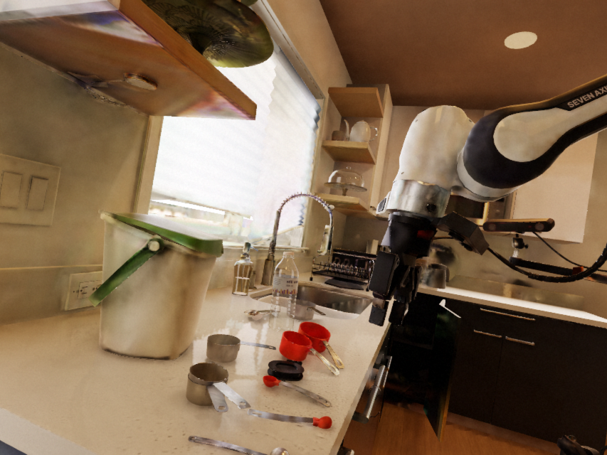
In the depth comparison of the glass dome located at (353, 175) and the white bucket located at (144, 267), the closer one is the white bucket.
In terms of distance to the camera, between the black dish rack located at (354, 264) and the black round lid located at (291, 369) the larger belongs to the black dish rack.
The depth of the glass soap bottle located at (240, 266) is 123 centimetres.
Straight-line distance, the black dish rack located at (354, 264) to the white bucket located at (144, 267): 179 centimetres.
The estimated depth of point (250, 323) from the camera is 91 centimetres.
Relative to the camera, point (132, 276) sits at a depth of 57 centimetres.
